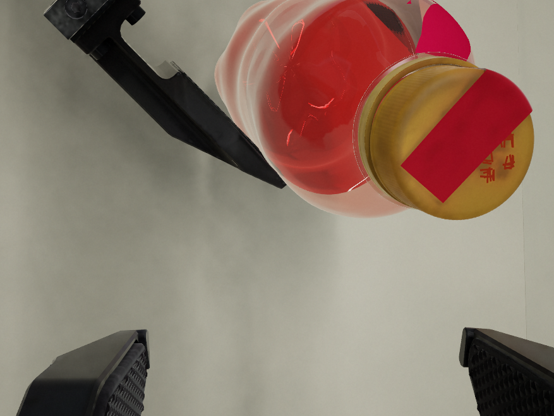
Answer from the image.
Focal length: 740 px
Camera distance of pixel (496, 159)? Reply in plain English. The z-distance from the camera to pixel (496, 159) is 0.141 meters.
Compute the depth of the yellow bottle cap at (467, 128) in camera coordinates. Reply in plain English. The yellow bottle cap at (467, 128) sits 0.138 meters from the camera.
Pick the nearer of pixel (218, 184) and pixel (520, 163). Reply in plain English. Between pixel (218, 184) and pixel (520, 163), the one closer to the camera is pixel (520, 163).
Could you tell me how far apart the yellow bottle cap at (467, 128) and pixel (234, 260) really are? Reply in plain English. A string stretched from the yellow bottle cap at (467, 128) to pixel (234, 260) would measure 0.173 meters.
